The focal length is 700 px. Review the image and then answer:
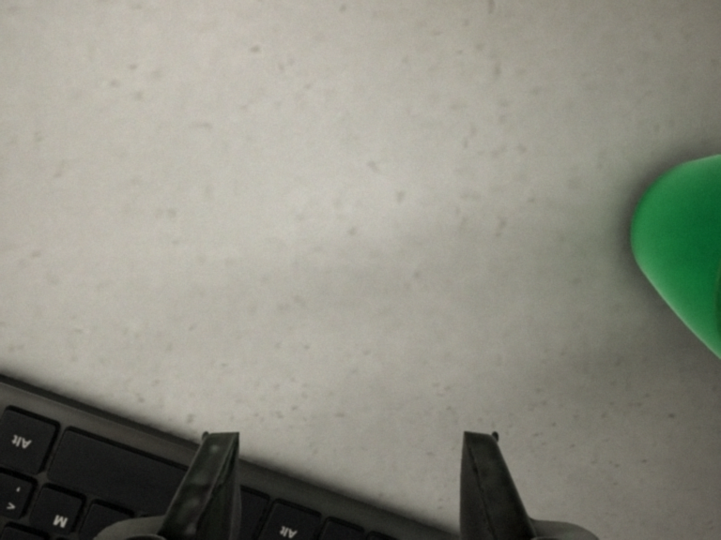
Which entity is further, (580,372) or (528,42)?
(580,372)

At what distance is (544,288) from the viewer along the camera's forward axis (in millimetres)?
269

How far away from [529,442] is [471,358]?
46mm

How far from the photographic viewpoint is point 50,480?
10.22 inches

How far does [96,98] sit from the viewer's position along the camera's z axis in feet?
0.780

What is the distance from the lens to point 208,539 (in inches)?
4.68

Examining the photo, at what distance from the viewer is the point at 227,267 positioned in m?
0.256

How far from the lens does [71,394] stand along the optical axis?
26.3 cm

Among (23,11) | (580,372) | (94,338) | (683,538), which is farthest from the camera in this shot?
(683,538)

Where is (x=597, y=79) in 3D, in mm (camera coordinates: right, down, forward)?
(85, -68, 251)

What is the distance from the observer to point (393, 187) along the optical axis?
0.254 meters

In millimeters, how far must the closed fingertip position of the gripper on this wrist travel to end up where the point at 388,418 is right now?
124

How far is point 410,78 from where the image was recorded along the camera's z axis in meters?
0.245

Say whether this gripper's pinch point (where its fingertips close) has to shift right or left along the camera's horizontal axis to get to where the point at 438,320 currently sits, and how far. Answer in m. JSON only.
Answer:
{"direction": "right", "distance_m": 0.032}

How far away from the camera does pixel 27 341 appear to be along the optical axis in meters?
0.256

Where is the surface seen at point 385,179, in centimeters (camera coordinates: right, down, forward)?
(0.9, -3.3, 25.3)

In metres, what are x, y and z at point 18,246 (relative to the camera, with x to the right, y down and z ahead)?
(-0.121, -0.008, 0.248)

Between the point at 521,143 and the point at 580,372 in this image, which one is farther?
the point at 580,372

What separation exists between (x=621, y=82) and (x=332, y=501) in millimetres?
192

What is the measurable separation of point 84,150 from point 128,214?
0.026 m

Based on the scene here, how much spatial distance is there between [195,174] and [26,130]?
2.28 inches

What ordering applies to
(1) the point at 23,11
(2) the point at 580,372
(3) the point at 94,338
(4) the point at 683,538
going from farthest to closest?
(4) the point at 683,538, (2) the point at 580,372, (3) the point at 94,338, (1) the point at 23,11

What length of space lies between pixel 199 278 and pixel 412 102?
0.327 feet

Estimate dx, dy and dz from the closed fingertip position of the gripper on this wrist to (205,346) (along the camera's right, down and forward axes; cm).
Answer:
(-5.6, -1.6, 10.8)

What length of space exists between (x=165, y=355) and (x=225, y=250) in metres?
0.047

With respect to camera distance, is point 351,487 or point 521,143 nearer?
point 521,143

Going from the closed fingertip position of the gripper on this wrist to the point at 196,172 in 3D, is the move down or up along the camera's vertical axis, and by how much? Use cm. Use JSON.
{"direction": "up", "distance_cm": 7.9}
